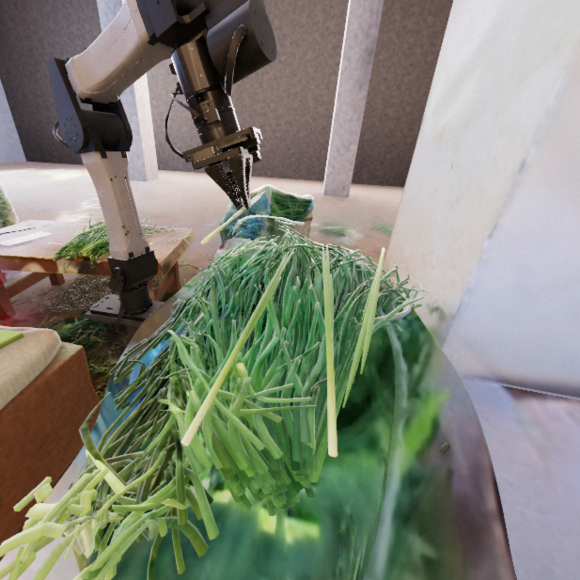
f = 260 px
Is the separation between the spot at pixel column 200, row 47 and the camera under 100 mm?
no

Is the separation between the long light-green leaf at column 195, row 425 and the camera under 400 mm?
yes

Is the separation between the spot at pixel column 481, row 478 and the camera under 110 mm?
no

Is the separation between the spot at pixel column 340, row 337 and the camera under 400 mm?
yes

